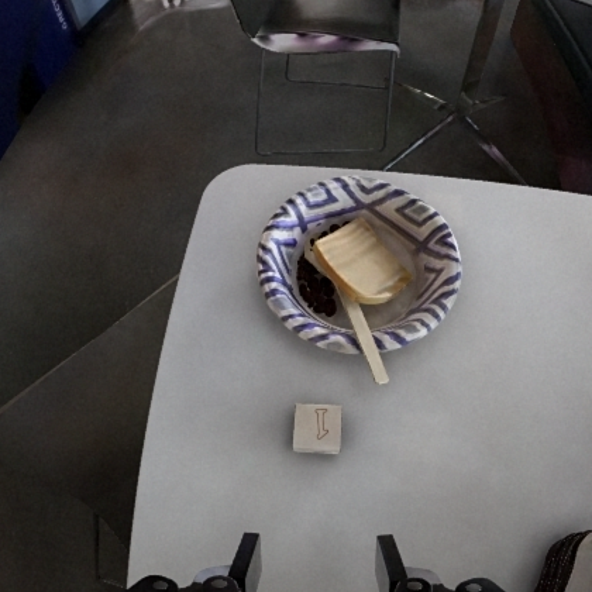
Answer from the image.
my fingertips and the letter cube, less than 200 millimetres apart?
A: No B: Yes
B
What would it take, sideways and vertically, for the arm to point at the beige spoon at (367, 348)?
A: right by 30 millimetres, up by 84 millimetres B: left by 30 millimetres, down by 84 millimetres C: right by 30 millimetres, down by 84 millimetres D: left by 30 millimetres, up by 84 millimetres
A
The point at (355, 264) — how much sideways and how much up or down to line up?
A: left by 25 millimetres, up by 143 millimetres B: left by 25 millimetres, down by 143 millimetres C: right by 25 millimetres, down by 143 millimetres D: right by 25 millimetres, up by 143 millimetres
D
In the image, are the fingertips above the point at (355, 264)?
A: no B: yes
A
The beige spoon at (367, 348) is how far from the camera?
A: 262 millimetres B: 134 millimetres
A
